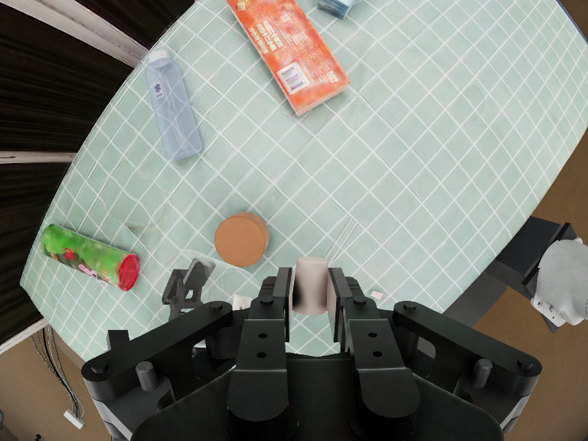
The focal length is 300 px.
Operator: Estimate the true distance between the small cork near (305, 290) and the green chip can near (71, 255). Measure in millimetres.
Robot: About 484 mm.
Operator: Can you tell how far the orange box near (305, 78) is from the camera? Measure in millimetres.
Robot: About 372 mm.
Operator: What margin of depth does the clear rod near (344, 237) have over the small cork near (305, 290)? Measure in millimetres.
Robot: About 303 mm.
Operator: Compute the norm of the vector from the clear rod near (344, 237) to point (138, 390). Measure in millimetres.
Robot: About 400 mm.
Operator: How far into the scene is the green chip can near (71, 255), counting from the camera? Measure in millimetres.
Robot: About 423 mm.
